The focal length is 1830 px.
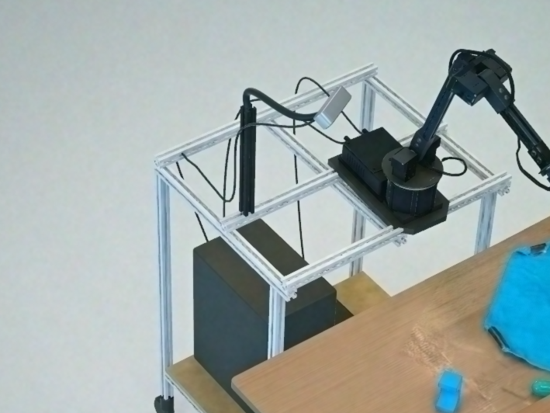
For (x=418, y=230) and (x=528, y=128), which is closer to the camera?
(x=528, y=128)

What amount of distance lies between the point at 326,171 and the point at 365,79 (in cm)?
31.0

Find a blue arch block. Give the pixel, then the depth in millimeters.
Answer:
[450,386], 2802 millimeters

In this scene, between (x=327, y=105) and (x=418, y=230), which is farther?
(x=418, y=230)

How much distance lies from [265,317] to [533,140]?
0.68 m

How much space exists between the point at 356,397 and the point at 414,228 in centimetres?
42.5

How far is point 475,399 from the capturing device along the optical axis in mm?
2865

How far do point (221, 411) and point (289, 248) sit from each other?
0.36m

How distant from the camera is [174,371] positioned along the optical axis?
11.962 ft

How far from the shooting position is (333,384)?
113.45 inches

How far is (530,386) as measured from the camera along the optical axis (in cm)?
288.7

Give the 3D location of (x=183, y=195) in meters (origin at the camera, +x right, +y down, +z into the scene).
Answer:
(-0.164, -0.020, 3.282)

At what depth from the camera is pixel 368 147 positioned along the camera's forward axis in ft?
10.68

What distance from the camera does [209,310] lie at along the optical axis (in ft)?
11.54

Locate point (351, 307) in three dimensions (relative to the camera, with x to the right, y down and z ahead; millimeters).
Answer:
(158, 210, 3793)

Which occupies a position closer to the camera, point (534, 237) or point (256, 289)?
point (534, 237)

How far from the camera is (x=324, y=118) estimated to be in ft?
9.34

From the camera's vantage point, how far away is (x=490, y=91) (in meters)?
2.92
